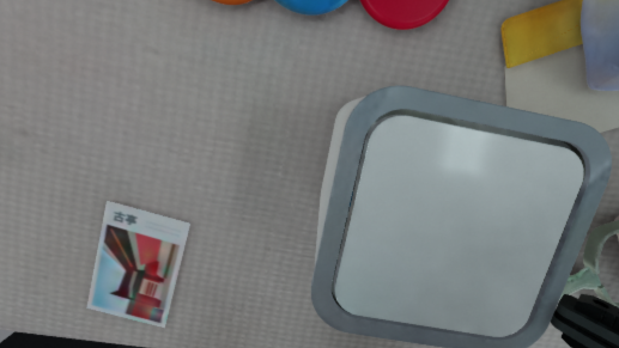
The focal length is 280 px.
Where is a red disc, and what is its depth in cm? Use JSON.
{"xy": [411, 0], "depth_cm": 26.6}
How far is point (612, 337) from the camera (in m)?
0.14
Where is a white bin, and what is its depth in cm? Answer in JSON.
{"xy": [426, 264], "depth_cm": 15.3}
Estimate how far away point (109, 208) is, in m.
0.31
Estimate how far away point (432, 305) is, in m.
0.16
